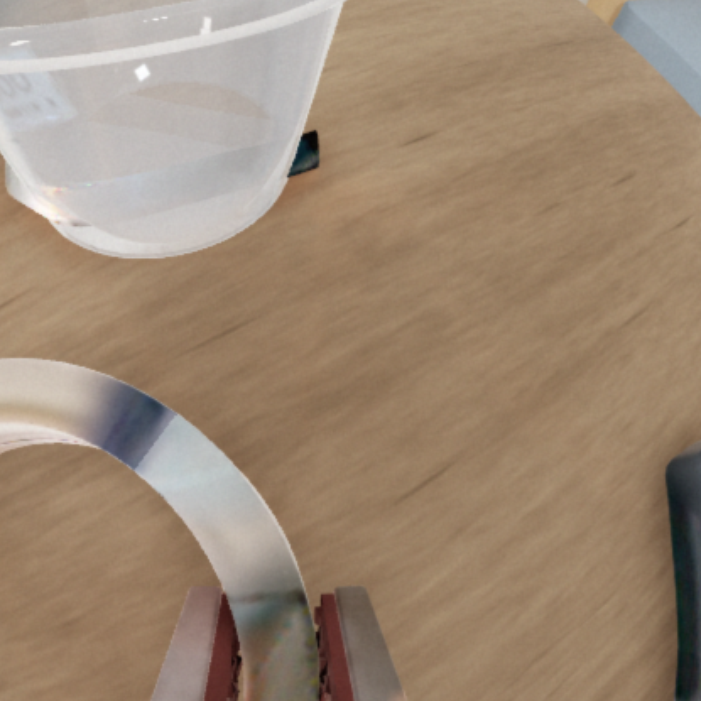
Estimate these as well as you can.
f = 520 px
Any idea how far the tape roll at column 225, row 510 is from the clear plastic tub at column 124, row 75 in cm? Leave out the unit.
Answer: 7.1
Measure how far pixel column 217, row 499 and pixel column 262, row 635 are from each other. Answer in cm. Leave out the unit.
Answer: 2.1
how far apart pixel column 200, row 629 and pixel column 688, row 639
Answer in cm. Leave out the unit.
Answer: 14.0
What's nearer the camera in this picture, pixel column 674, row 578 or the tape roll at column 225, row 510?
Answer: tape roll at column 225, row 510
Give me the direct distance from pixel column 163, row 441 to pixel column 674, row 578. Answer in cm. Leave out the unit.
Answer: 14.8
